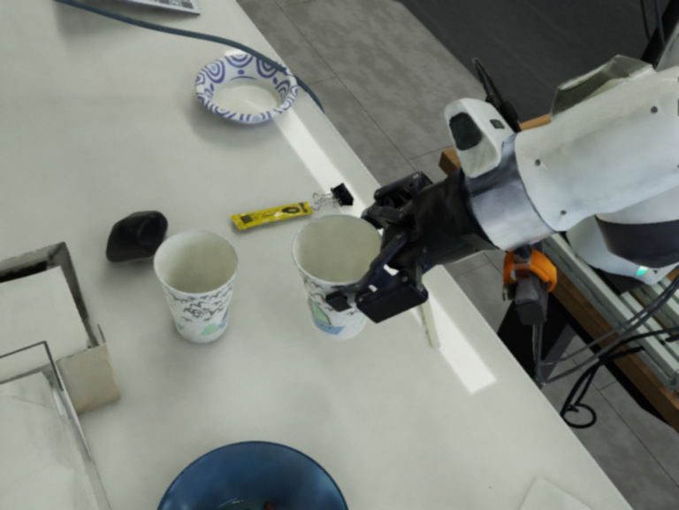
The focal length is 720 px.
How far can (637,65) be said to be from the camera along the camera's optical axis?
591 millimetres

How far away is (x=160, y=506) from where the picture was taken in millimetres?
641

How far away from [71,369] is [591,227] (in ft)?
2.427

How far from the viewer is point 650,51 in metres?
1.287

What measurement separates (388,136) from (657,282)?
140.0 centimetres

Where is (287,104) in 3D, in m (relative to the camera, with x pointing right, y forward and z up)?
(-0.075, 1.050, 0.217)

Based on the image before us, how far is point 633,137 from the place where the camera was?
0.503m

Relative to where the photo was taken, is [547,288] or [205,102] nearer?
[547,288]

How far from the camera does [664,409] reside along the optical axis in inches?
39.64

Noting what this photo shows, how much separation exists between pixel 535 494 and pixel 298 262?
1.134ft

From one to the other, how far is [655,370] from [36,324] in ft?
2.630

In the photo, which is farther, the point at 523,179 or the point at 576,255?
the point at 576,255

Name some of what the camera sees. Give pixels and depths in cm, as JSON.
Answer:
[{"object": "yellow condiment packet", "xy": [247, 218], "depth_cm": 94.6}, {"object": "binder clip", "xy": [347, 199], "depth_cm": 97.7}, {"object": "cream spoon", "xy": [428, 320], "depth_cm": 87.3}, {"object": "paper cup", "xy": [207, 283], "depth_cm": 84.2}, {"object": "patterned dish", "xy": [258, 90], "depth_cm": 111.9}]

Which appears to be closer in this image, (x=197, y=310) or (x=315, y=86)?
(x=197, y=310)

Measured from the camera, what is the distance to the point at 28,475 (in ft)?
1.968

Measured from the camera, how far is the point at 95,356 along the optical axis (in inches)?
27.39

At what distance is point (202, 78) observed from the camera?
106.8 cm

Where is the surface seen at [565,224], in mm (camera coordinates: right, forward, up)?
(176, 565, 24)
